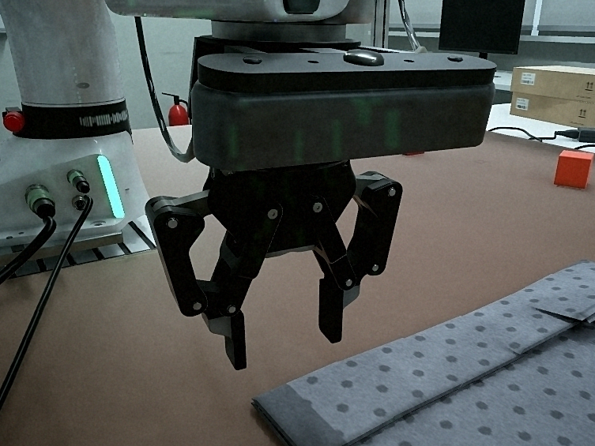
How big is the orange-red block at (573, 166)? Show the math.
Physical span: about 6.6 cm
Edges: (570, 186), (577, 151)
Span in pixels = sqrt((577 - 570)^2 + (186 - 151)^2) = 36 px
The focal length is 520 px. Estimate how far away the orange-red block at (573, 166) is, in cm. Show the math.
Distance from the camera = focal length * physical span / span in pixels = 520 * 6.6 / 36 = 95.3 cm
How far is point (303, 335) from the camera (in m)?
0.458
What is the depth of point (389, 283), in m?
0.555
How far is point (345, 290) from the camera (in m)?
0.313
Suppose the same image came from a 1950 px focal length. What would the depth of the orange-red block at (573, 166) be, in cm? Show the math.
Distance from the camera = focal length * physical span / span in pixels = 1950 * 6.6 / 36 = 357.5 cm
